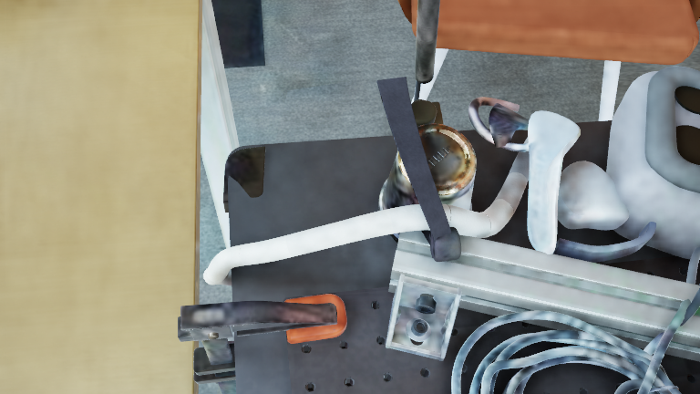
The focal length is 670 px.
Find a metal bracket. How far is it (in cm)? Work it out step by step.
Position in the image: (411, 316)
Opposite edges: (413, 353), (430, 281)
Span in the image = √((430 − 413)² + (353 − 281)²) = 74 px
True span ≈ 5.1 cm
Distance = focal length × true span / span in the image = 670 × 5.1 / 74 = 46.2 cm
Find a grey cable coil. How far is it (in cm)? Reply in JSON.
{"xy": [650, 368], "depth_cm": 41.1}
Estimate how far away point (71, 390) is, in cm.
54.0
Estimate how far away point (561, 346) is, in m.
0.45
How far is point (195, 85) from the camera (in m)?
0.70
